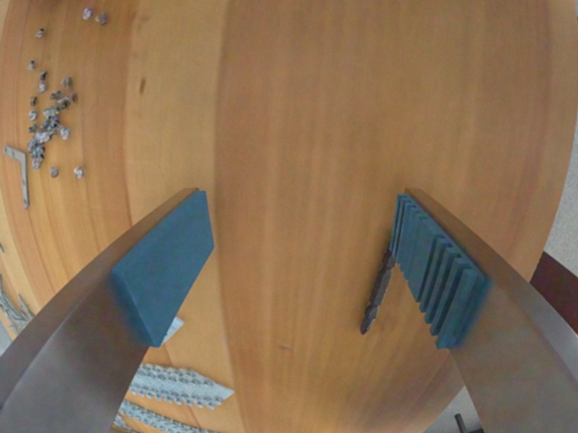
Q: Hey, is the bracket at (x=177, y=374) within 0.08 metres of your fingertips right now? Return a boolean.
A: false
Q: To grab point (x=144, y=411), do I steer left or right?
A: left
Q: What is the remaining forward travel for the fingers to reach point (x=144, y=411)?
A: 0.013 metres
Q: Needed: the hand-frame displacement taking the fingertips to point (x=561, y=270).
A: right: 0.380 metres, then down: 0.144 metres, then forward: 0.129 metres
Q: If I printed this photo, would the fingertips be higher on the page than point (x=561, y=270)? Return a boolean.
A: true
